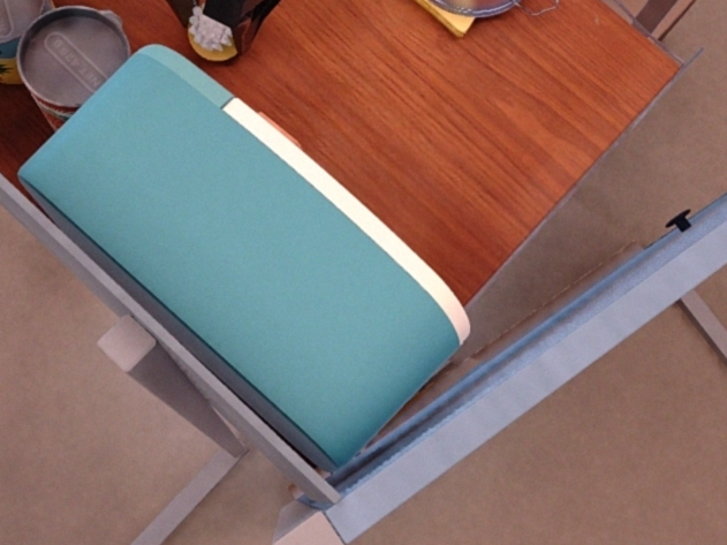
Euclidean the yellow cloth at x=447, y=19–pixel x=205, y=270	0.3 m
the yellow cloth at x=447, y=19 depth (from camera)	0.6 m
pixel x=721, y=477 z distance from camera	1.3 m
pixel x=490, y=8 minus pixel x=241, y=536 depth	-0.6 m
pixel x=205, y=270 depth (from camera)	0.4 m
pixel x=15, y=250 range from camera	1.3 m
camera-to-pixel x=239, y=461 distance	1.2 m
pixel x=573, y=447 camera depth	1.3 m
